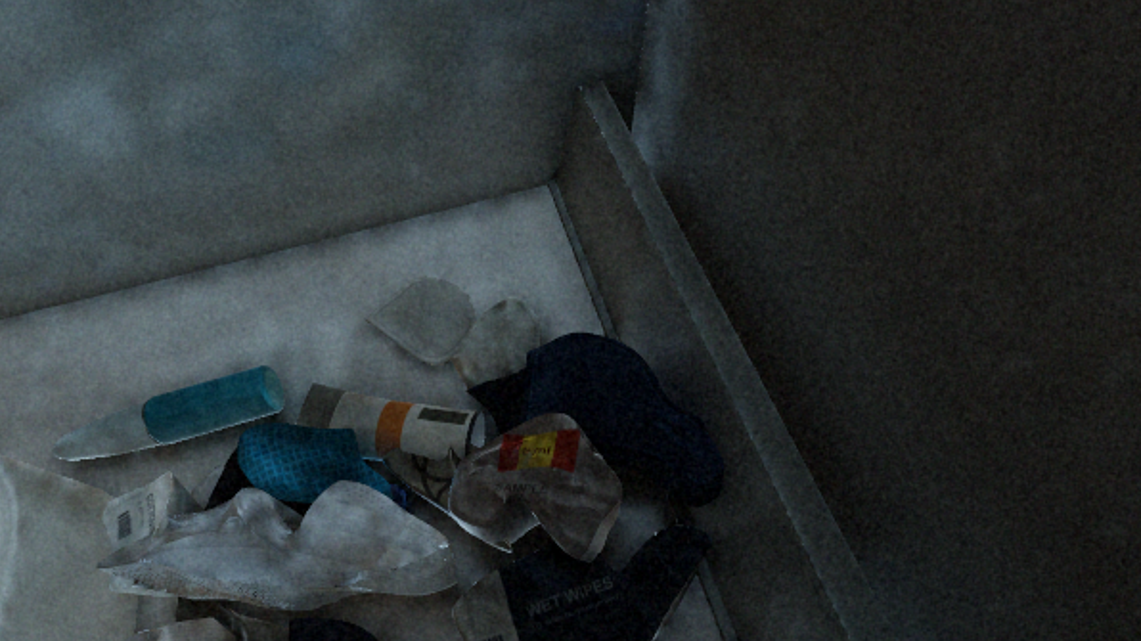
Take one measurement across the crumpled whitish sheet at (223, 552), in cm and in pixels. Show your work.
Physical size ≈ 12.4 cm
Endpoints: (97, 563), (445, 535)
Size in pixels = √((445 - 97)² + (563 - 535)²) = 349 px
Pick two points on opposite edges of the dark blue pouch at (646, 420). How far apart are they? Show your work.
Physical size ≈ 9.6 cm
Endpoints: (526, 362), (721, 456)
Size in pixels = √((721 - 526)² + (456 - 362)²) = 216 px
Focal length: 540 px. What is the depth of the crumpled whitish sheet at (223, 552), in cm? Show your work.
Distance = focal length · physical size / size in pixels = 540 · 12.4 / 349 = 19.2 cm
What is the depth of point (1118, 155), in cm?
10.3
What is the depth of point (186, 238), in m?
0.328
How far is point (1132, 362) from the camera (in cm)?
10.9
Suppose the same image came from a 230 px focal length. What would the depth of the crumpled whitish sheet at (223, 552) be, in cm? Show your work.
Distance = focal length · physical size / size in pixels = 230 · 12.4 / 349 = 8.2 cm
